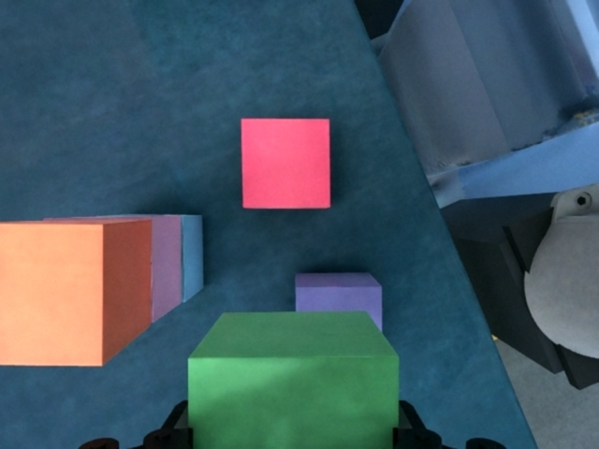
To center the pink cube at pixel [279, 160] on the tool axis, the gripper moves 1 centimeter left and 13 centimeters up.
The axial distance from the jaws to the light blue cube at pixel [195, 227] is 20 centimeters.
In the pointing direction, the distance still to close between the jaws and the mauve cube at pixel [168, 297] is 13 centimeters.
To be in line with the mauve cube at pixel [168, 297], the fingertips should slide 9 centimeters left.
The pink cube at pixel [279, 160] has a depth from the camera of 34 centimeters.
